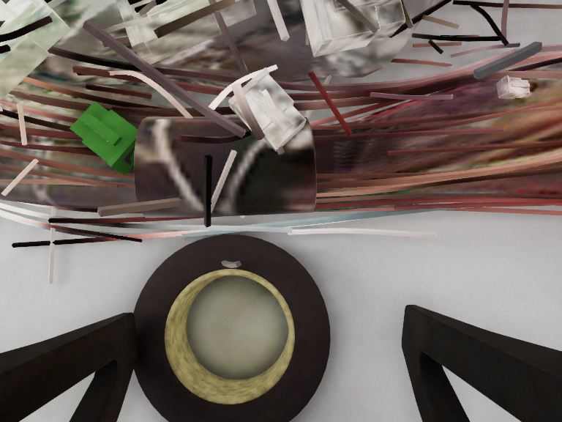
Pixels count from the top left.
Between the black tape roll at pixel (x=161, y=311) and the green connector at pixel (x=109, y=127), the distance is 6 cm.
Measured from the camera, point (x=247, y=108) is 9 cm away.
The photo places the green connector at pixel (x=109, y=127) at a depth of 12 cm.
